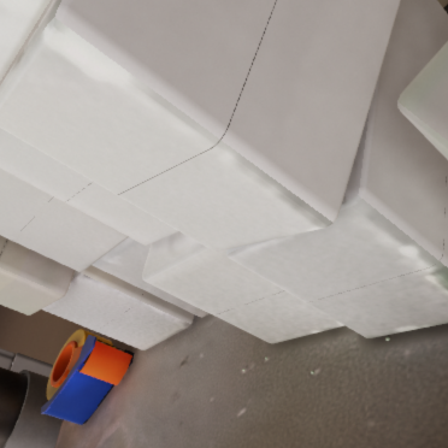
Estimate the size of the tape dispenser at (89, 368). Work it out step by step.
Actual size ≈ 13.1 cm
Edge pixels: (64, 420), (105, 338)
Size in pixels = √((105 − 64)² + (420 − 338)²) = 92 px
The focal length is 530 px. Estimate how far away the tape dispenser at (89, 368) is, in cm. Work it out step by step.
Depth = focal length × actual size / size in pixels = 530 × 13.1 / 92 = 75.5 cm
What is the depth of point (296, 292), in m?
0.38
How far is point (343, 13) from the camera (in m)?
0.28
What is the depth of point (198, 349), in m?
0.63
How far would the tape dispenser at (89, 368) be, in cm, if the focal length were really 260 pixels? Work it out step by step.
Depth = focal length × actual size / size in pixels = 260 × 13.1 / 92 = 37.0 cm
